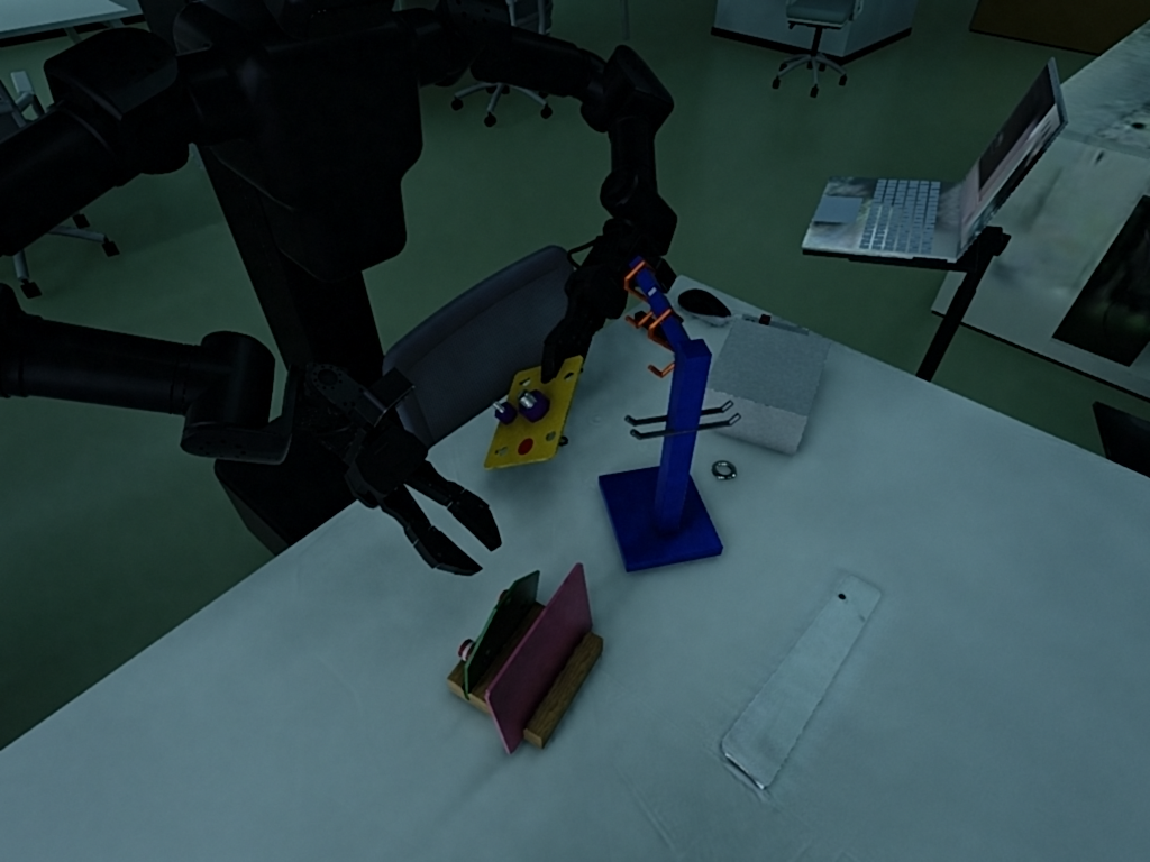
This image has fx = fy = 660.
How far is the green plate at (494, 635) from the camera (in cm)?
67.5
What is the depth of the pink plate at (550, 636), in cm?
66.8
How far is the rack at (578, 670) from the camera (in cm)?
69.7
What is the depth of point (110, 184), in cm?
71.8
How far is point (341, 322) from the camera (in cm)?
129.4
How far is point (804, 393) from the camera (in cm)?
97.0
